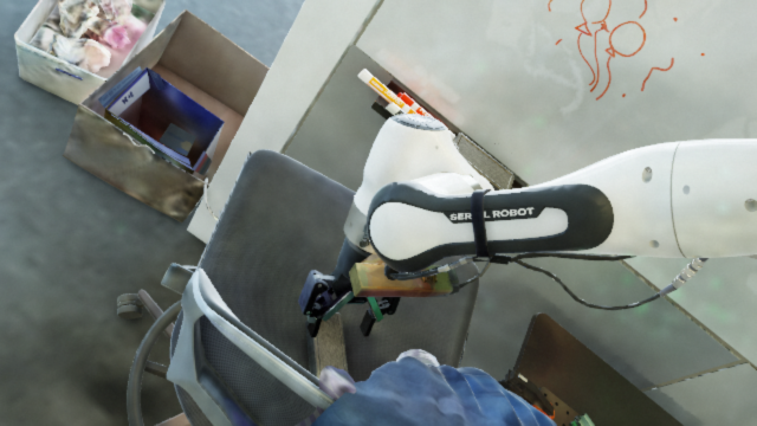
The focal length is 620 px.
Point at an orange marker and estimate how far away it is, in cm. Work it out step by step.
Position in the image: (388, 97)
Endpoints: (360, 72), (407, 111)
Span in the image = √((407 − 360)² + (111 − 72)²) = 61 px
Real span ≈ 10.2 cm
Distance = focal length × real span ÷ span in the image = 620 × 10.2 ÷ 61 = 103.7 cm
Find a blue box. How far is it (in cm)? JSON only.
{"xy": [188, 130], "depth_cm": 171.3}
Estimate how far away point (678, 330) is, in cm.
119.2
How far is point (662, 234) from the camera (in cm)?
55.0
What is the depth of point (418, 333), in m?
1.04
